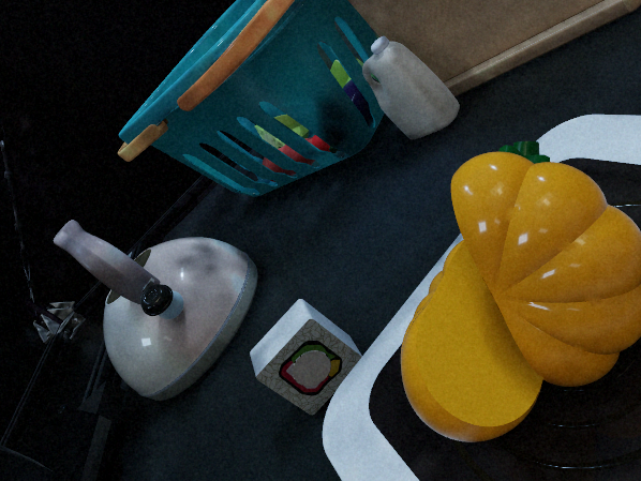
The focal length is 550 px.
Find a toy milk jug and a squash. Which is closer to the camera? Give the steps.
Toy milk jug: pixel (411, 78), depth ≈ 33.3 cm
Squash: pixel (540, 254), depth ≈ 11.5 cm
Depths: 11.5 < 33.3
Closer: squash
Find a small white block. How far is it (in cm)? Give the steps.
Position in the image: (315, 372)
Opposite edges: (276, 392), (332, 321)
Apparent span = √((332 − 276)² + (392 − 321)²) = 90 px
Real span ≈ 4.1 cm
Depth = focal length × real span ÷ apparent span = 550 × 4.1 ÷ 90 = 25.1 cm
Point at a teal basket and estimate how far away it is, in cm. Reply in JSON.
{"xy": [287, 5], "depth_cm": 32.8}
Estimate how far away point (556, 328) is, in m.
0.118
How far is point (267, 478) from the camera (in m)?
0.253
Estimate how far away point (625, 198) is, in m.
0.163
